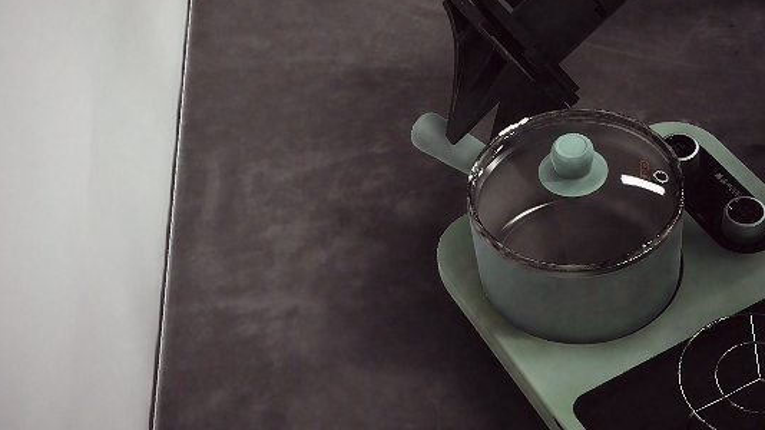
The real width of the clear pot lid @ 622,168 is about 0.156 meters.
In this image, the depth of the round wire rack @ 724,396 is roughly 0.949 meters.
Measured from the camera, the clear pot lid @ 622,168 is 0.999 meters away.
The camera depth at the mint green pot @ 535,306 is 1.007 meters.
